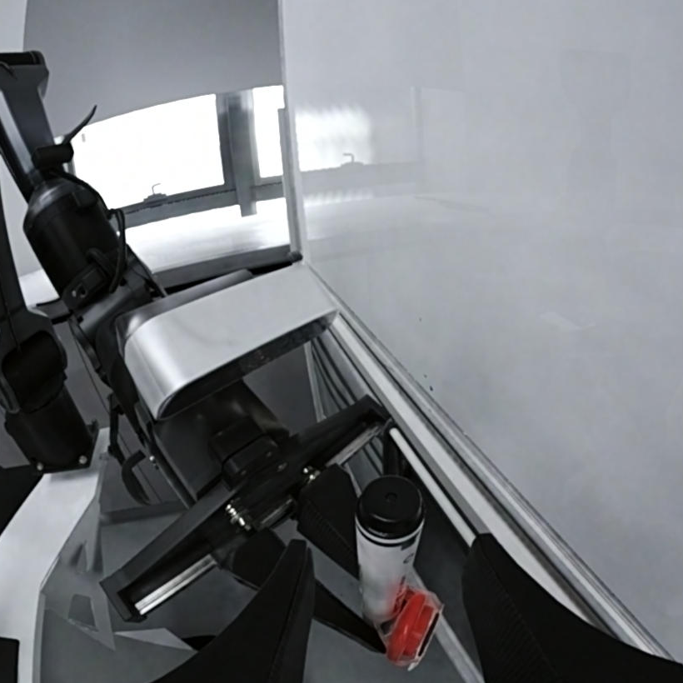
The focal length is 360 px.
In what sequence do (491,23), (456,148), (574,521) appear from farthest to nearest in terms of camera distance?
1. (456,148)
2. (574,521)
3. (491,23)

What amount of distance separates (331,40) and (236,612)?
3.911 ft

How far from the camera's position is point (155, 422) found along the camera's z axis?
131 mm

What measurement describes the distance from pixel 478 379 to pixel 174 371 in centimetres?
18.2

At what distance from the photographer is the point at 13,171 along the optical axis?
151mm

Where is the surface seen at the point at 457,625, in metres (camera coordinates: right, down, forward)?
(0.274, 0.725, 0.679)

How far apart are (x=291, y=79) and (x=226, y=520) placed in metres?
0.628

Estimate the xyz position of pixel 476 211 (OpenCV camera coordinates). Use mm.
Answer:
(72, -69, 175)

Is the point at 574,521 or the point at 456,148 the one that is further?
the point at 456,148

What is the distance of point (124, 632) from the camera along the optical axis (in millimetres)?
527

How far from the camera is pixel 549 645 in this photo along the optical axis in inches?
1.64

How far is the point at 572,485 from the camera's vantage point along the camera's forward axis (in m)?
0.145

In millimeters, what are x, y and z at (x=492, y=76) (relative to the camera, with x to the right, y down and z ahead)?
(70, -126, 127)

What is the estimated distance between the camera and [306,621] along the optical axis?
7.3 cm

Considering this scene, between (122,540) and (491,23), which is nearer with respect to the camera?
(491,23)

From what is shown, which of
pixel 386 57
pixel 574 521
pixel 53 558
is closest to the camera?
pixel 574 521

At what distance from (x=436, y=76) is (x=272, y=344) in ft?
0.599

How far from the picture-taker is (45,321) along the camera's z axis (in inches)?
11.79

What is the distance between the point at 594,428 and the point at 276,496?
0.449 feet

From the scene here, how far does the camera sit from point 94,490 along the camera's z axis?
1.084ft

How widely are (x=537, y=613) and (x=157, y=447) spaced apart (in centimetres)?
15.1

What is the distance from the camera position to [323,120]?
0.382 metres
